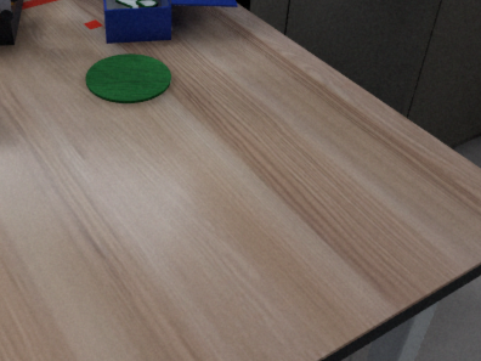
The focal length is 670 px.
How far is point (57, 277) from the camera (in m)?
0.577
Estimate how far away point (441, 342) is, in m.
1.365
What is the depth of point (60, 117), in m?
0.756
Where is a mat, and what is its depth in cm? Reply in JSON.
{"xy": [134, 79], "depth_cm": 80.7}
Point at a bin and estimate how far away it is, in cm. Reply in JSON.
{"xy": [135, 23], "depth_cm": 86.5}
